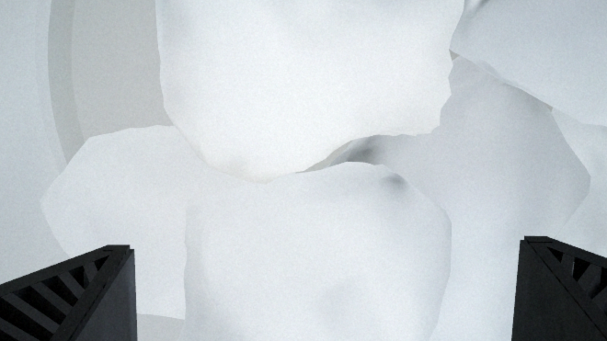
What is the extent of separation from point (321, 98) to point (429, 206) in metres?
0.022

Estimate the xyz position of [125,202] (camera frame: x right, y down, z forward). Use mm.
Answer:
(-26, 5, 118)

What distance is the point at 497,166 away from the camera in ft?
0.399

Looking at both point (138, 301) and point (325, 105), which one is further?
point (138, 301)

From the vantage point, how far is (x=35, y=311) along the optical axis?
2.90 inches

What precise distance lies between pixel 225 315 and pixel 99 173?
0.095 feet

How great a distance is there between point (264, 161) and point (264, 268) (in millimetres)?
15

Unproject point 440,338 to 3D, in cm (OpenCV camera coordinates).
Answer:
(2.2, 2.7, 13.1)

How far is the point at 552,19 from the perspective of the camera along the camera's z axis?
102 mm

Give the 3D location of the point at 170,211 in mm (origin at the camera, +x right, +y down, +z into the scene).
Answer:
(-19, 6, 120)

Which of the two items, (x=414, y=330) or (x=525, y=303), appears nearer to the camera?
(x=525, y=303)

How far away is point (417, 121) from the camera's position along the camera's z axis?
11.1cm

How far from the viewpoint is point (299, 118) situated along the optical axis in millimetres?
99

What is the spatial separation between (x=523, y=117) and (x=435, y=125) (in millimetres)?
17

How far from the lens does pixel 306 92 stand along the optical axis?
100 mm

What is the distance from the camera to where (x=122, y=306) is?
0.085 meters

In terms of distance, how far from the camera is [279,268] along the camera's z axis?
0.105m

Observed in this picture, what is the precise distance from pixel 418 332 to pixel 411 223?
16mm

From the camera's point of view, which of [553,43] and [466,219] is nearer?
[553,43]

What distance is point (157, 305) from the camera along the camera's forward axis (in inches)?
5.03
